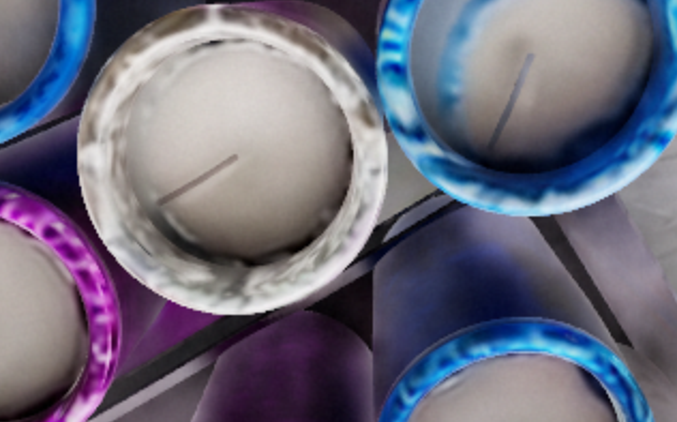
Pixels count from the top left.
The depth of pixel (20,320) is 16.3 centimetres.
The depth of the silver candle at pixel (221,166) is 16.2 centimetres.
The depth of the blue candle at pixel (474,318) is 16.3 centimetres.
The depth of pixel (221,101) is 16.0 centimetres.
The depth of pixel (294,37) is 14.5 centimetres.
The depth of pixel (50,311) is 16.2 centimetres.
